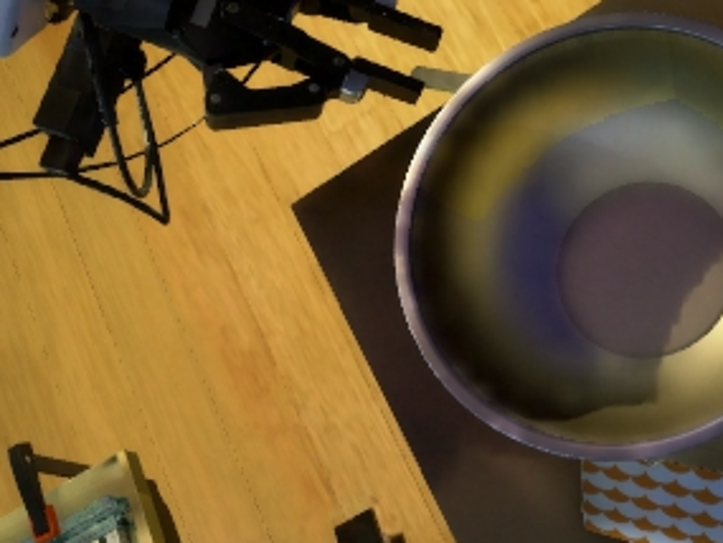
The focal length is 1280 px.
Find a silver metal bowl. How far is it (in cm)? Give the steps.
Location: (663, 285)
Edges: (625, 13), (625, 461)
Size in the image = 461 - 13 = 448 px
Actual size ~ 19.5 cm
Depth = focal length * actual size / size in the image = 1280 * 19.5 / 448 = 55.7 cm
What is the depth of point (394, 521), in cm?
214.6
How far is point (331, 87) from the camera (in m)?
0.634
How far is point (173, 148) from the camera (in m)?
2.554
